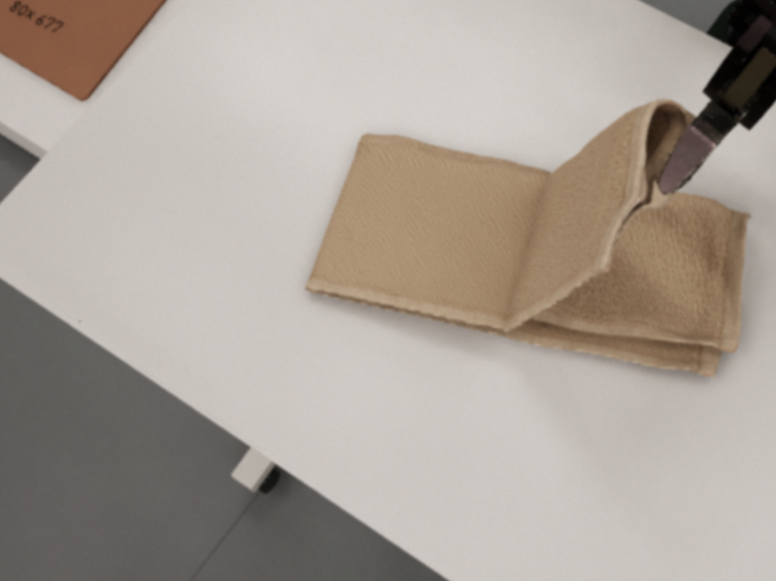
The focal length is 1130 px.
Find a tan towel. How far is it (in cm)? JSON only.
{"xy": [543, 261], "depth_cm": 98.0}
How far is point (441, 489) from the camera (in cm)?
99.2
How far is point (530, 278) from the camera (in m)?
1.00
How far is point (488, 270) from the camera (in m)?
1.04
